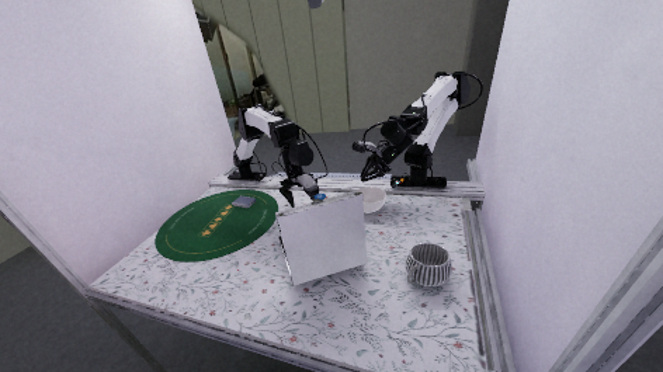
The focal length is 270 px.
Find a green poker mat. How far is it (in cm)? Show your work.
Position in the image: (186, 240)
Opposite edges: (155, 246), (277, 205)
Apparent span = √((277 − 155)² + (246 − 205)²) = 129 px
True span ≈ 48.6 cm
Distance = focal length × true span ÷ apparent span = 270 × 48.6 ÷ 129 = 101.7 cm
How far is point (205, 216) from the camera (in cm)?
114.1
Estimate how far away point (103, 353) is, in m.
1.58
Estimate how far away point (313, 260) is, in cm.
68.2
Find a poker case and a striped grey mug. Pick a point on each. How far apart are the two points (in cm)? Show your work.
Poker case: pixel (325, 228), depth ≈ 64.5 cm
Striped grey mug: pixel (419, 266), depth ≈ 64.5 cm
Difference across the image ≈ 24.0 cm
Depth difference = 64.5 − 64.5 = 0.0 cm
Total distance = √(difference across the image² + depth difference²) = √(24.0² + 0.0²) = 24.0 cm
